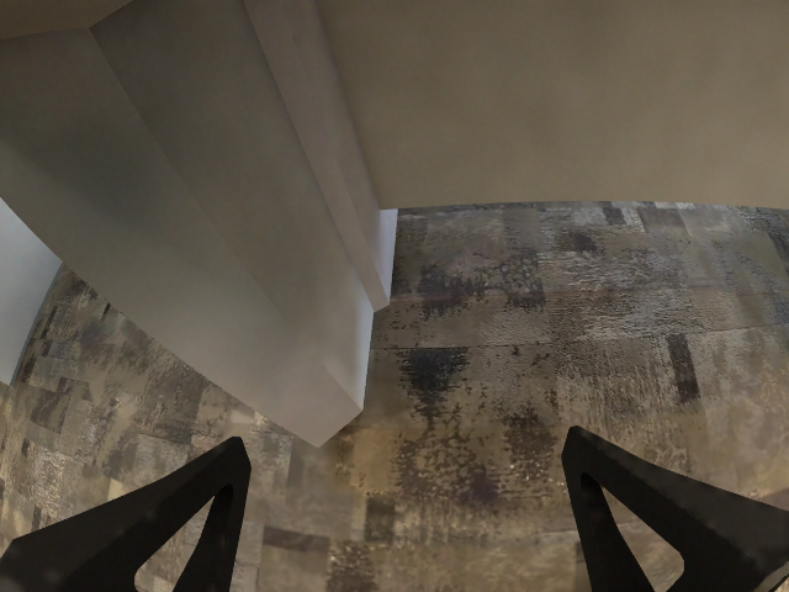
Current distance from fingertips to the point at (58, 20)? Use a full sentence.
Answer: The gap from the gripper tips to the point at (58, 20) is around 36.4 centimetres.
